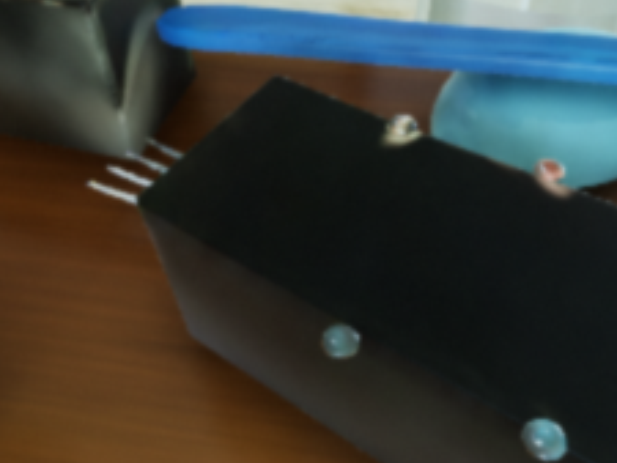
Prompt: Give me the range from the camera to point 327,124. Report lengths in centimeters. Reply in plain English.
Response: Its depth is about 11.7 centimeters.

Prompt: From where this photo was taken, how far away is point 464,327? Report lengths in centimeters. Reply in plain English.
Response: Somewhere near 8.4 centimeters.

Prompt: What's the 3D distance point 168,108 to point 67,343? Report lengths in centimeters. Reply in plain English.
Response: 8.6 centimeters or so.

